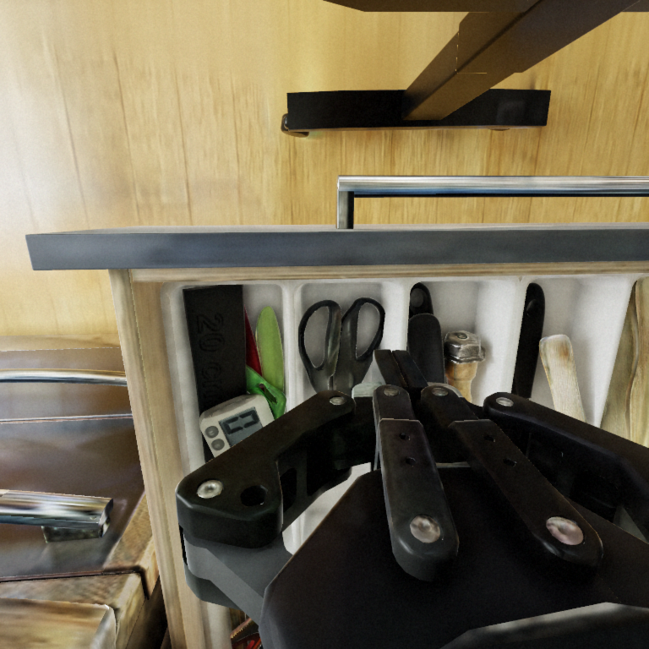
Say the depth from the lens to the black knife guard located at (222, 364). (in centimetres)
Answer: approximately 33.0 cm
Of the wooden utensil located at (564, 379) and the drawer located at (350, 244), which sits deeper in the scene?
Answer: the wooden utensil
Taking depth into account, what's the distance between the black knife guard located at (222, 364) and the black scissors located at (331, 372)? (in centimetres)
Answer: approximately 9.7 cm
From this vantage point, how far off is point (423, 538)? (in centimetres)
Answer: approximately 6.4 cm
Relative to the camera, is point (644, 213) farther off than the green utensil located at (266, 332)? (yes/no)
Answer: yes
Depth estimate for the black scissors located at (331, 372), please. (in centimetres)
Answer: approximately 33.8 cm
